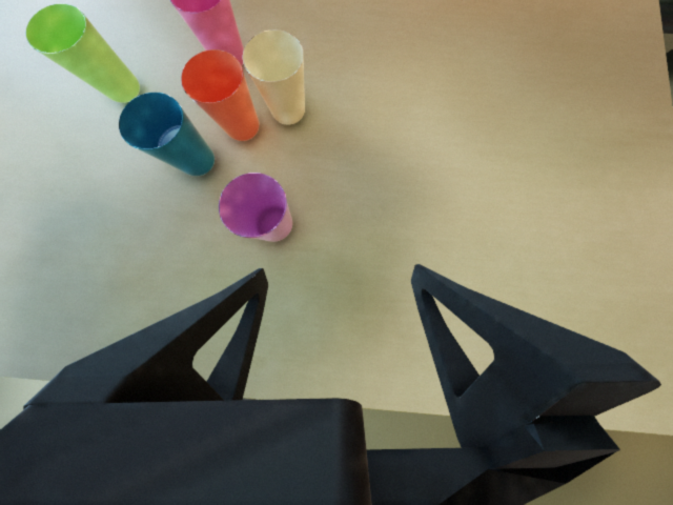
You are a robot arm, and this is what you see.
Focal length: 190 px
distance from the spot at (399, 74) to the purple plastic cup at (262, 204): 33 cm.
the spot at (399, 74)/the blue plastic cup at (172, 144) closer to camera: The blue plastic cup at (172, 144).
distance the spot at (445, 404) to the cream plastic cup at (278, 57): 55 cm.
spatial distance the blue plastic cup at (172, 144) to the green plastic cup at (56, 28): 26 cm.
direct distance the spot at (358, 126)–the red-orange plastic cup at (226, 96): 21 cm.
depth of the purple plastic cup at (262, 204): 29 cm.
